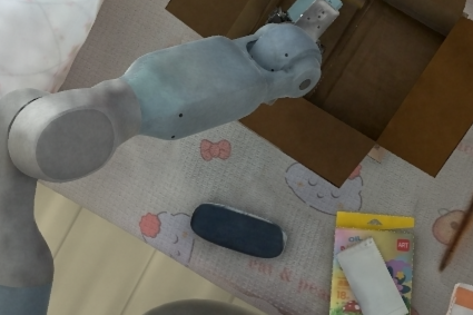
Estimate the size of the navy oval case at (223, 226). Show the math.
Real size ≈ 16.3 cm
Endpoints: (191, 216), (284, 245)
Apparent size = sqrt((284 - 191)^2 + (245 - 216)^2) = 97 px
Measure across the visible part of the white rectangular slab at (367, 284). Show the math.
Real size ≈ 6.7 cm
Endpoints: (352, 292), (390, 273)
Apparent size = sqrt((390 - 352)^2 + (292 - 273)^2) = 42 px
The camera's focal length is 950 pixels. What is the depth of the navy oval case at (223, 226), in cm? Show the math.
Depth = focal length * real size / apparent size = 950 * 16.3 / 97 = 159.6 cm
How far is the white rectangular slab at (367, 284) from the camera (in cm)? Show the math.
Depth = focal length * real size / apparent size = 950 * 6.7 / 42 = 151.5 cm
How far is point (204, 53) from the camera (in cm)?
116.6
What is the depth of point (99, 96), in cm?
104.5
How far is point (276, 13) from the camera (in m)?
1.438
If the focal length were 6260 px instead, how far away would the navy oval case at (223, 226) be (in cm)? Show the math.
Depth = focal length * real size / apparent size = 6260 * 16.3 / 97 = 1051.9 cm
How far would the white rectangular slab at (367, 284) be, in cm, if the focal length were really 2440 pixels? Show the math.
Depth = focal length * real size / apparent size = 2440 * 6.7 / 42 = 389.2 cm
